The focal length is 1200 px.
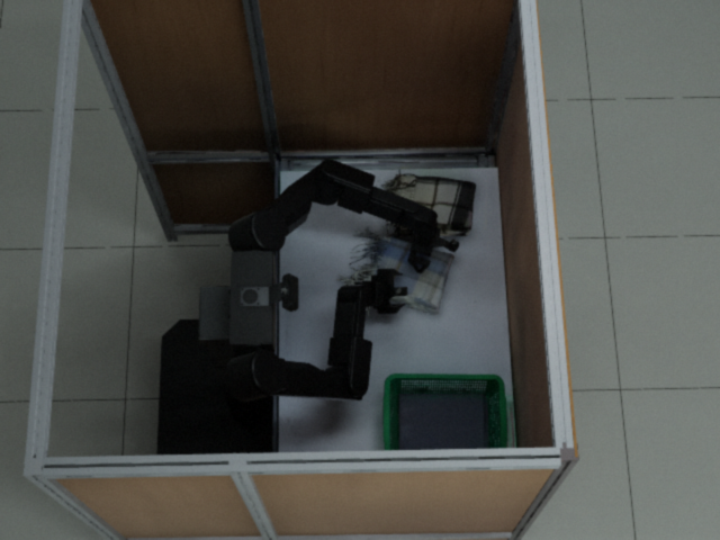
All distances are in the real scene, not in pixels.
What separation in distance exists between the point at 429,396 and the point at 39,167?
202.7 centimetres

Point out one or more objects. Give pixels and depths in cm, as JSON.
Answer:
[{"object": "green plastic basket", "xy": [390, 380], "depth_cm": 350.6}]

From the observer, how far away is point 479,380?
11.536 feet

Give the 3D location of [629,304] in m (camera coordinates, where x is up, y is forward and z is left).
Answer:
(-0.128, 4.499, -1.007)

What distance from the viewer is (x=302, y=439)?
355.4 cm

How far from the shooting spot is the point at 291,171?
387.4 centimetres

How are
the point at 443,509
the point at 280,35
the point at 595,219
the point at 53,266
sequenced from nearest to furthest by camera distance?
1. the point at 53,266
2. the point at 443,509
3. the point at 280,35
4. the point at 595,219

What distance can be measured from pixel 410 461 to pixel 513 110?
4.198 feet

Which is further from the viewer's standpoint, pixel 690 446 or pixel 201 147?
pixel 690 446

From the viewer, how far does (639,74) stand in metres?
4.857

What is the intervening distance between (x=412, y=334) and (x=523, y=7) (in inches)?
43.62

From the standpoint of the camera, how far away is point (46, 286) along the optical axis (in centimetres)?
275.5

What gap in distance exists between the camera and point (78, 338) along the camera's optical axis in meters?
4.465

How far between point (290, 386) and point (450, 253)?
0.800 metres

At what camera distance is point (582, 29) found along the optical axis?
4935mm

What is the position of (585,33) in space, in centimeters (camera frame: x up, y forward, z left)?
(97.0, 493.0, -92.4)

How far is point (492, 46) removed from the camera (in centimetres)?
339.0
